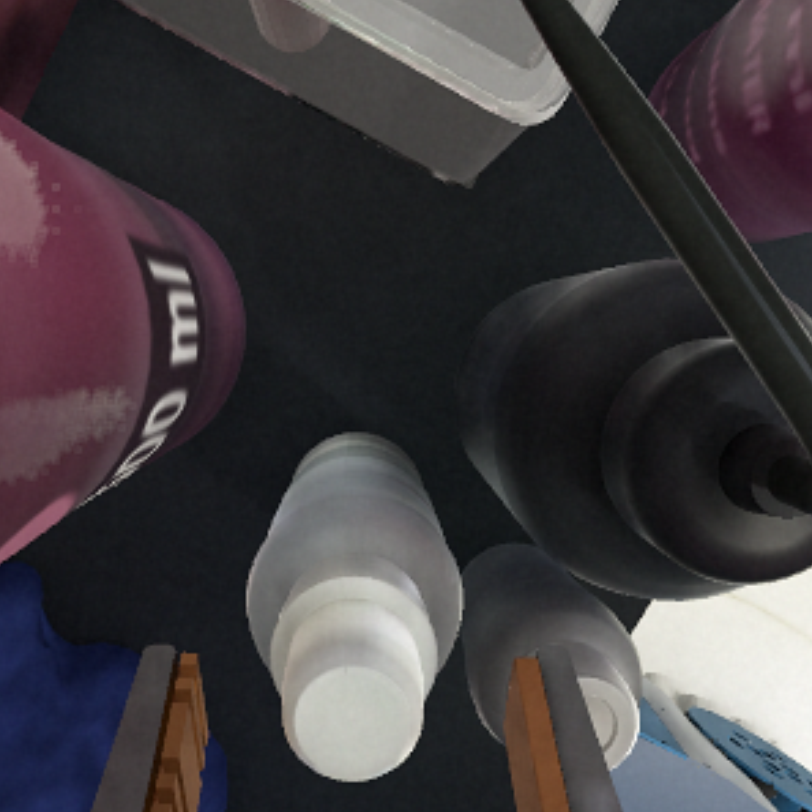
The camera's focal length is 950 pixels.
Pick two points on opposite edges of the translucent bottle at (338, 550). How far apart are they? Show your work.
True span ≈ 3.0 cm
Edges: (260, 548), (453, 555)
Apparent span = √((453 − 260)² + (555 − 548)²) = 193 px
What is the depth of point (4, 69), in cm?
21.1
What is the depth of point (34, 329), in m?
0.083
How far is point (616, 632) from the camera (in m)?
0.186
